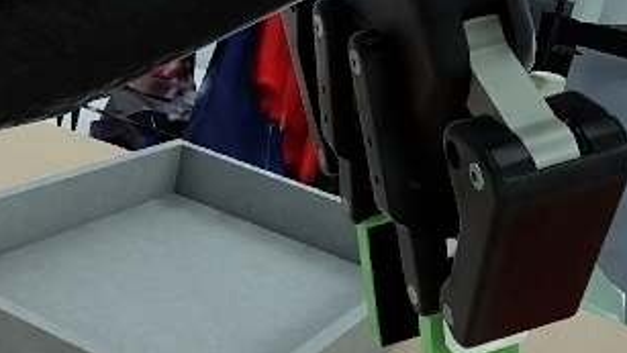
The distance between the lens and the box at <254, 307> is 0.570 m.
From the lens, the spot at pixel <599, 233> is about 0.207 m away.
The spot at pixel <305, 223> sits 0.670 m from the camera.
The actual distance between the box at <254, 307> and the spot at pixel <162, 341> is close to 0.073 m.
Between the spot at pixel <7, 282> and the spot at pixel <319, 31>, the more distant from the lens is the spot at pixel <7, 282>.
